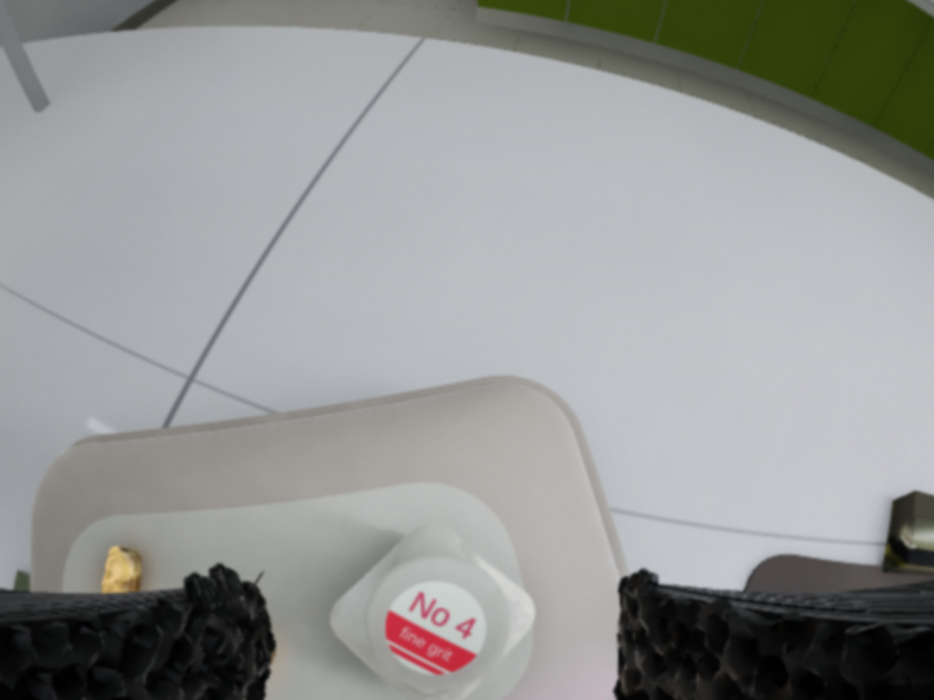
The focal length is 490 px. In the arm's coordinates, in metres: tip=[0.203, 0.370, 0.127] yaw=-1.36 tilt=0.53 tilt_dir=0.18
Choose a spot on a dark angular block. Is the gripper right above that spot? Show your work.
Dark angular block: at (923, 563)
Where the gripper would land: (437, 623)
Offset right in the picture ≈ 0.362 m
Offset up in the picture ≈ -0.048 m, ignoring height (the point only appears above the landing spot because of the viewpoint)
Picture right, in the arm's axes = (cos(yaw), sin(yaw)) = (cos(-1.36), sin(-1.36)) = (0.209, -0.978)
Picture up, in the arm's axes = (-sin(yaw), cos(yaw)) = (0.978, 0.209)
Move = offset right × picture right + offset up × picture up = 0.362 × (0.209, -0.978) + (-0.048) × (0.978, 0.209) = (0.029, -0.364) m
Goal = tip + move = (0.203, 0.370) + (0.029, -0.364) = (0.232, 0.006) m
Distance to move = √(0.029² + (-0.364)²) = 0.365 m
Lined up (within 0.02 m)? 0.365 ≥ 0.02, so no
